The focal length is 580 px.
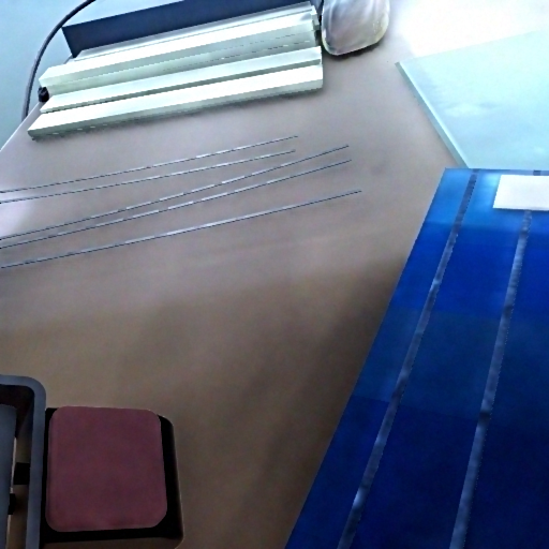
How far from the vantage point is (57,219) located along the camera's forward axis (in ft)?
0.933

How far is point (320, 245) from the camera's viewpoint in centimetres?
22.4

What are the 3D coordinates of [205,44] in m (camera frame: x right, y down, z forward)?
(-0.047, -0.155, 0.391)

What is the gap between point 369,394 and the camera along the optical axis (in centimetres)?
12.2

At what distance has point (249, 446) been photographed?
157mm

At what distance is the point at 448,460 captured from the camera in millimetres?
106

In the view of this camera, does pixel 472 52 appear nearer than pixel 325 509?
No

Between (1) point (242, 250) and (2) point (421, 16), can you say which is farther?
(2) point (421, 16)

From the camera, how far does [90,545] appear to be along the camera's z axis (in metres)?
0.100

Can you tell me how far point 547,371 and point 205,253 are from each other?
5.78 inches

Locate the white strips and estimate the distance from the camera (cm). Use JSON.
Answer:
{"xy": [150, 79], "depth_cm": 39.8}

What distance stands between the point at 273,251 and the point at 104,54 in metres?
0.306

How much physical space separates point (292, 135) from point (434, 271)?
0.170 metres

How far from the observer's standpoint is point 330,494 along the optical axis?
0.105 m

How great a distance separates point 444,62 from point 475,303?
24.4 cm

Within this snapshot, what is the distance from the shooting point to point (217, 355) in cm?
18.7

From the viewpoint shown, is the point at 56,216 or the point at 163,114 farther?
the point at 163,114

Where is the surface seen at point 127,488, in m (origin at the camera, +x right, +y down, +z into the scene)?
(-0.026, 0.038, 0.102)
